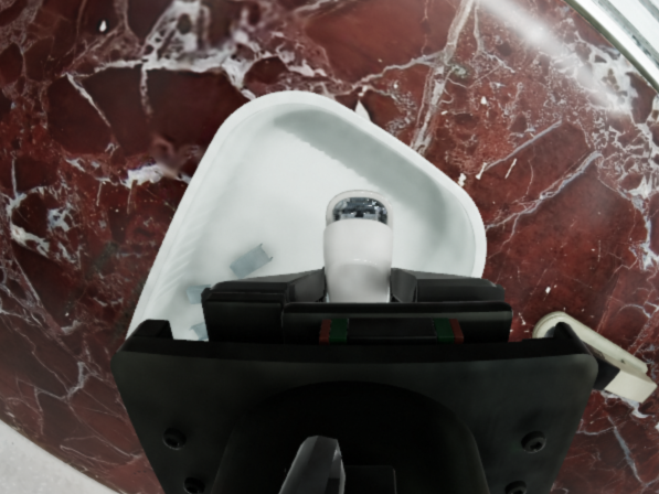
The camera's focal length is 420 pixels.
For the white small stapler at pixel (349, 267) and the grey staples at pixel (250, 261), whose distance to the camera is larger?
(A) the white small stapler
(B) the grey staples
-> B
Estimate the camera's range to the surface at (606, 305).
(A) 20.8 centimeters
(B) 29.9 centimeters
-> B
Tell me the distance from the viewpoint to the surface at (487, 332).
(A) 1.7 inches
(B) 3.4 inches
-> B
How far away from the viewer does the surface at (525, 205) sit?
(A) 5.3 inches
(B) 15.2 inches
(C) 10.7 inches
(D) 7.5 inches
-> C
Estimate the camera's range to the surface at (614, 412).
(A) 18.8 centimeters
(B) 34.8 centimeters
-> B
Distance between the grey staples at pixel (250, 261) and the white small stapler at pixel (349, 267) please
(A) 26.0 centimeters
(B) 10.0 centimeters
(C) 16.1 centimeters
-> C
